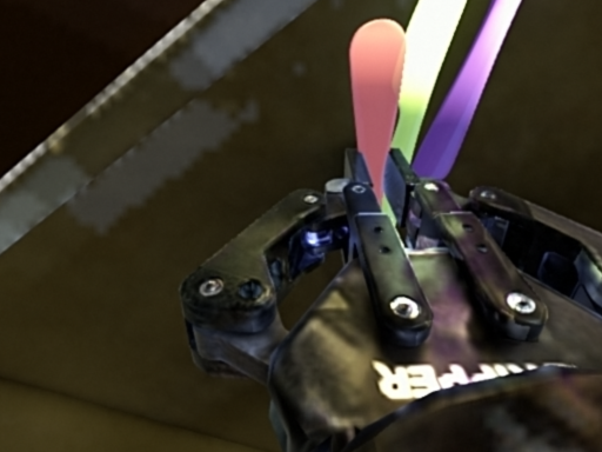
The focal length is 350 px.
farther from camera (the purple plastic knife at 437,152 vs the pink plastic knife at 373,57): The purple plastic knife.
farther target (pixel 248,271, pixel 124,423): Pixel 124,423.
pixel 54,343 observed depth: 0.242 metres.
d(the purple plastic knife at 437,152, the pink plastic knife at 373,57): 0.066 metres.
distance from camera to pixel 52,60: 0.027 metres.
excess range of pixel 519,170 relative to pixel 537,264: 0.082 metres.
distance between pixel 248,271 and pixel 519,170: 0.180 metres.
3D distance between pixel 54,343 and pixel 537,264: 0.269 metres.
